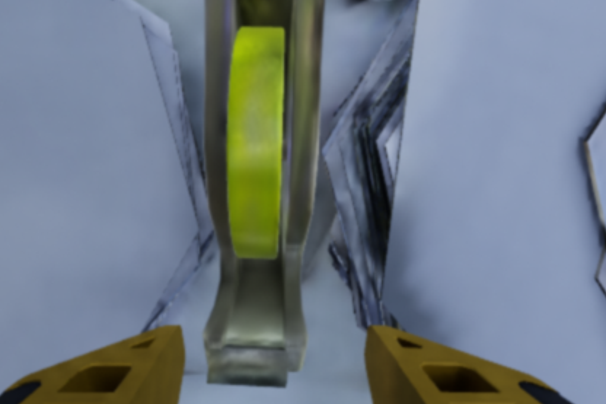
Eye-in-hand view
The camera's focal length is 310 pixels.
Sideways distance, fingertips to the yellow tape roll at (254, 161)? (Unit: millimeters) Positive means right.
-8
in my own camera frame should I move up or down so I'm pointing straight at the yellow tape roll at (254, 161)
up
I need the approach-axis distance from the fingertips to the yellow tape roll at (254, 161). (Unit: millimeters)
50
